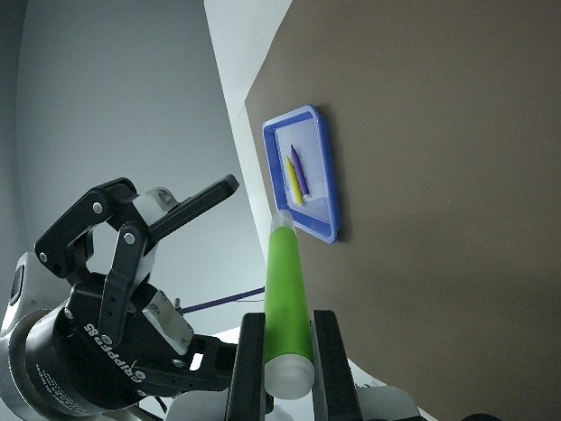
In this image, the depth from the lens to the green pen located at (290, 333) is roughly 74 millimetres.
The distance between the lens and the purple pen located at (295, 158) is 647 millimetres.
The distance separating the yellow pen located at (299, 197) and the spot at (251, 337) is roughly 625 millimetres.
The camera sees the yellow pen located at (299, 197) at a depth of 686 millimetres.
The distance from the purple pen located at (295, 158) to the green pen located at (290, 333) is 592 millimetres.
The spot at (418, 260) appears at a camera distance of 363 millimetres.
